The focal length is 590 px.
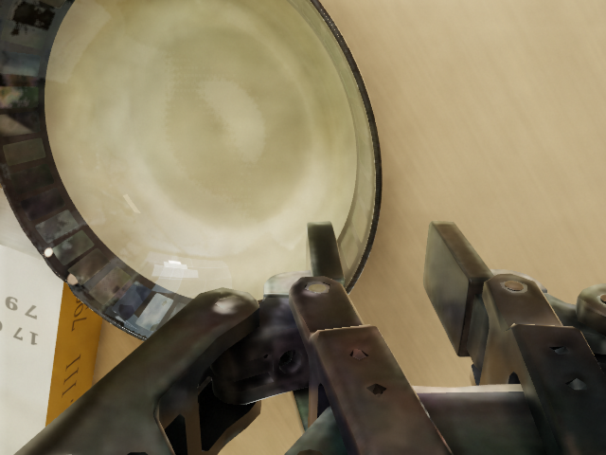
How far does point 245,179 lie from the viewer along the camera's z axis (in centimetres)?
30.6

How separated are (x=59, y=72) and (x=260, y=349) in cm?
23.4

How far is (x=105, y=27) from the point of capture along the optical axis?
0.288 metres

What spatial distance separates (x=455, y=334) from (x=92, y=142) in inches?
9.46

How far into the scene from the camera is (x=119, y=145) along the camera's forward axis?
321 millimetres

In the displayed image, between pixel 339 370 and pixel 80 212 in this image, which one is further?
pixel 80 212

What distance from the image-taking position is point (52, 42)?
0.936ft

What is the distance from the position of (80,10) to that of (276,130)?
0.351ft

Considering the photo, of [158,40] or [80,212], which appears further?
[80,212]

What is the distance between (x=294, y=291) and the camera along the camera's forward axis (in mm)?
125

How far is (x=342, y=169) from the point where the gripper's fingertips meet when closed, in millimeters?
99

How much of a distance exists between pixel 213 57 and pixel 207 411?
0.205 metres

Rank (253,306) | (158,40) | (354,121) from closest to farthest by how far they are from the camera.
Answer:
(253,306) < (354,121) < (158,40)

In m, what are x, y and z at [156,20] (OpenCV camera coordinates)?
(-0.070, -0.100, 0.285)

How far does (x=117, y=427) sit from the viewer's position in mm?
86

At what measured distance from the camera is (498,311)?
11.9cm

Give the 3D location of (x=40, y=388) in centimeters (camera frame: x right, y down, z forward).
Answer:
(-16.8, 10.3, 37.8)

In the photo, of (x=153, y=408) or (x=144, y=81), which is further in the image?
(x=144, y=81)

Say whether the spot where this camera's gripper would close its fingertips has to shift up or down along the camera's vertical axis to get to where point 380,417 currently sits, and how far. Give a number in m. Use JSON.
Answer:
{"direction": "down", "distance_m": 0.020}

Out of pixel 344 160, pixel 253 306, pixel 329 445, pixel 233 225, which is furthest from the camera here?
pixel 233 225

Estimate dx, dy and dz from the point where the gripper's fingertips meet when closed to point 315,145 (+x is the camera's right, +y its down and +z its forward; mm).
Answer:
(-16, -46, 106)

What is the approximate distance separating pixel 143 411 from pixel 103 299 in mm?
233

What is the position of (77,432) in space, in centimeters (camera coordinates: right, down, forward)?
(-3.3, 3.0, 8.6)

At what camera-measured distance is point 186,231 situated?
325 millimetres

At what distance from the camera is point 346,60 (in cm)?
21.2

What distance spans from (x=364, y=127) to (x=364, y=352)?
141 millimetres

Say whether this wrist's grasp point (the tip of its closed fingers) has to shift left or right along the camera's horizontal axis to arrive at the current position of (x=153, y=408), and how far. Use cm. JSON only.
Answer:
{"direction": "left", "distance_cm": 4.5}
